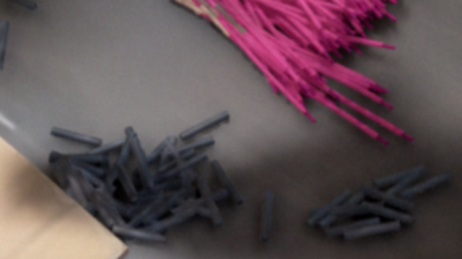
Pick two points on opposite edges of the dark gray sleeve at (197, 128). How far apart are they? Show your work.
Actual size ≈ 2.0 cm
Edge pixels: (180, 137), (228, 113)
Apparent size = √((228 - 180)² + (137 - 113)²) = 54 px
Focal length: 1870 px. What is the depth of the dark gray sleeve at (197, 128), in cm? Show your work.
Depth = focal length · actual size / apparent size = 1870 · 2.0 / 54 = 69.3 cm
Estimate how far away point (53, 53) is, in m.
0.722
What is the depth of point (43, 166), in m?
0.693
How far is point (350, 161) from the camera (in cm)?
69.1
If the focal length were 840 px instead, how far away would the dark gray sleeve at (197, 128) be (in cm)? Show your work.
Depth = focal length · actual size / apparent size = 840 · 2.0 / 54 = 31.1 cm
